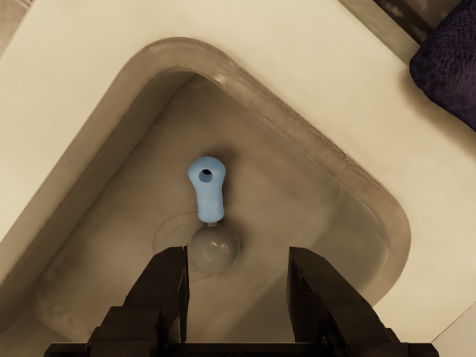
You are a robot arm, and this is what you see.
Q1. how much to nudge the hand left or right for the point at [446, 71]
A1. That's 84mm to the right.

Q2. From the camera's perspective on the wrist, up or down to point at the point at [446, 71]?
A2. Up, toward the point at [446, 71].

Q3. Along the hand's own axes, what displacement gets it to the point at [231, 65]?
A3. 2mm to the left, 80mm up and 41mm forward.

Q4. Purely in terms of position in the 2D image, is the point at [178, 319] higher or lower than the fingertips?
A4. In the 2D image, the point at [178, 319] appears lower than the fingertips.

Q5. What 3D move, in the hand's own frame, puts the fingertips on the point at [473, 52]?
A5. Go 94mm to the right, 84mm up and 25mm forward.

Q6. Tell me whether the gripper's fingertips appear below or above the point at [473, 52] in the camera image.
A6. The gripper's fingertips appear below the point at [473, 52] in the camera image.

